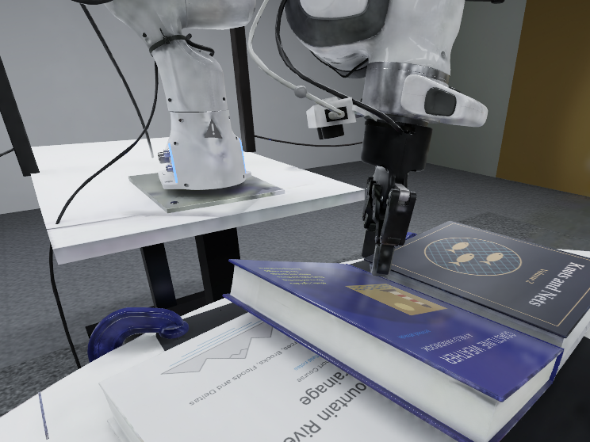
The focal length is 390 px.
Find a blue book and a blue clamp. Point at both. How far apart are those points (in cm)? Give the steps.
Blue book: at (468, 367), depth ≈ 24.5 cm
Blue clamp: at (105, 330), depth ≈ 40.3 cm
Offset across the image ≈ 32.4 cm
Depth offset = 40.3 - 24.5 = 15.8 cm
Total distance = √(offset across the image² + depth offset²) = √(32.4² + 15.8²) = 36.0 cm
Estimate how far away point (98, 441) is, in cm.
30.3
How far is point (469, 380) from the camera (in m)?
0.224
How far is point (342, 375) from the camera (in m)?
0.309
